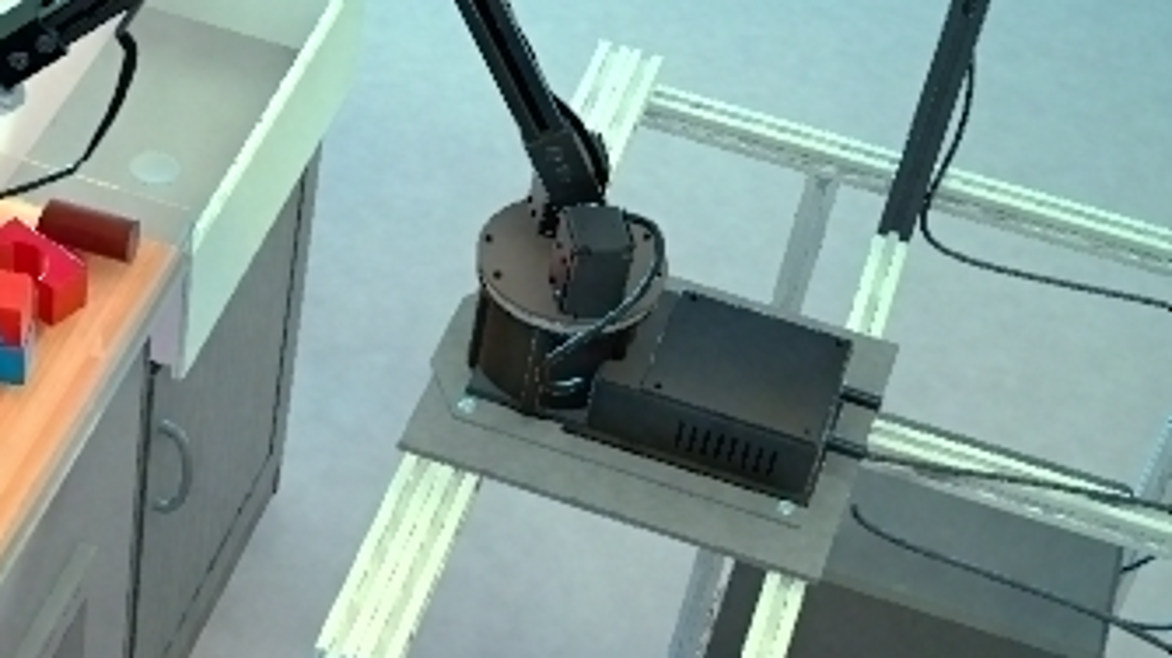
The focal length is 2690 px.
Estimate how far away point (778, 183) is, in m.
2.548
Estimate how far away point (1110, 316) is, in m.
2.455
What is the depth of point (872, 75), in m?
2.682
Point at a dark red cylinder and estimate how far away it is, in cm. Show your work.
Position in the image: (96, 236)
Endpoints: (39, 216), (139, 243)
Size in the image = √((139 − 39)² + (243 − 216)²) = 104 px
Real size ≈ 6.0 cm
Distance = focal length × real size ÷ size in the image = 2690 × 6.0 ÷ 104 = 155.2 cm
